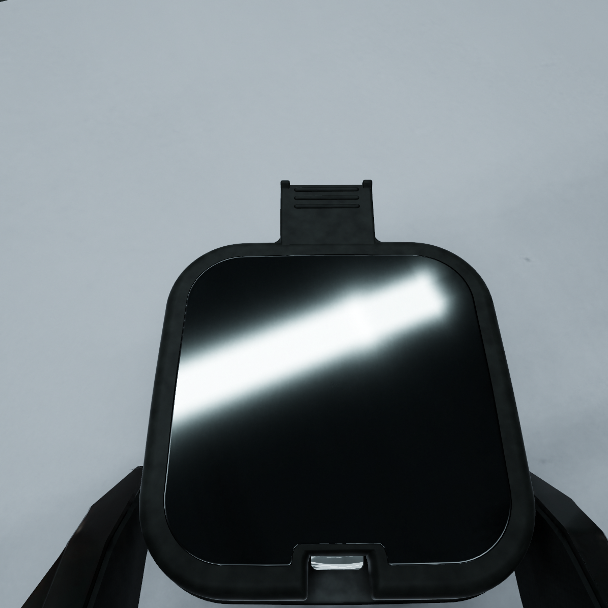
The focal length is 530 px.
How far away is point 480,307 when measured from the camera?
0.379 feet

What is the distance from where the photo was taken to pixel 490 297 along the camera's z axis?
0.117m

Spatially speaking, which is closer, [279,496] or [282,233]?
[279,496]

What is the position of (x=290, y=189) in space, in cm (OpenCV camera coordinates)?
(-0.3, -2.8, 13.1)

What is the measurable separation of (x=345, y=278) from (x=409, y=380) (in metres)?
0.027

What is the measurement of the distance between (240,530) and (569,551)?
0.059 m

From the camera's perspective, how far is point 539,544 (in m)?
0.106

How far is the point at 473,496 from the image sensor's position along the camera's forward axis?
0.317ft

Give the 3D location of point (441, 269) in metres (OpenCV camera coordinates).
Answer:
(0.031, -0.008, 0.120)

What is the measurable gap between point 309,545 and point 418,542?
1.9 centimetres

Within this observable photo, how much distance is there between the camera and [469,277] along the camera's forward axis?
11.9cm

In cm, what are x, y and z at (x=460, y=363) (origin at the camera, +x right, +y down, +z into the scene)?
(3.2, 1.2, 10.9)

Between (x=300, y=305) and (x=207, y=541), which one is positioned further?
(x=300, y=305)

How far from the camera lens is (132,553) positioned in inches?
4.28

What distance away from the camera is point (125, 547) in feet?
0.343

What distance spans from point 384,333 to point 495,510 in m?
0.039

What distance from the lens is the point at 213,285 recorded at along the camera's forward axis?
11.8 centimetres

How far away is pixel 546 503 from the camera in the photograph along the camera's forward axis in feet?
0.353

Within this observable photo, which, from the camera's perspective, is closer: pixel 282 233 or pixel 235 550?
pixel 235 550

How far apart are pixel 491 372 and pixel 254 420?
49 mm

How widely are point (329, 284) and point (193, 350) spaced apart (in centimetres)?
3.3
